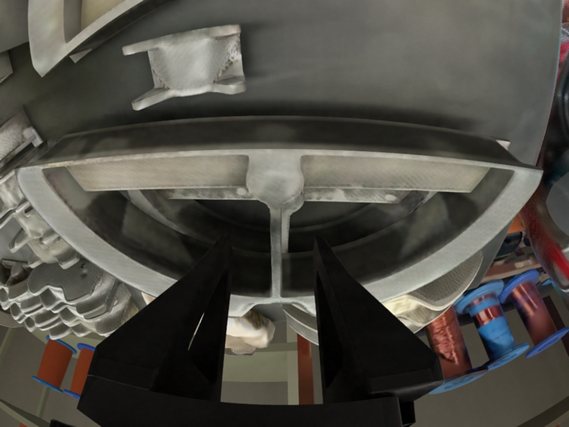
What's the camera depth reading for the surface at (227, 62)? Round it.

4 inches, roughly.

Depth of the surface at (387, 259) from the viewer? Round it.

Roughly 6 inches from the viewpoint.

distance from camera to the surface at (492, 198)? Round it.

I'd say 4 inches.

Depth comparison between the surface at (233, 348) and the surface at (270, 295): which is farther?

The surface at (233, 348) is further away.

